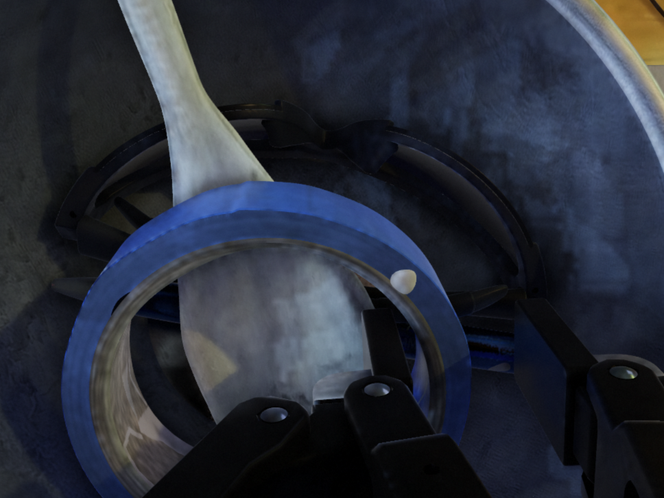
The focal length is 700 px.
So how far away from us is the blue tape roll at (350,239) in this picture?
Approximately 15.0 cm.

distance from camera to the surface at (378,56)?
Estimated at 21.3 cm.

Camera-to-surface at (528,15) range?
Close to 18.4 cm.

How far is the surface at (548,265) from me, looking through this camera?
That's 21.0 cm.

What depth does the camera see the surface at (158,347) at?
21.3 cm.

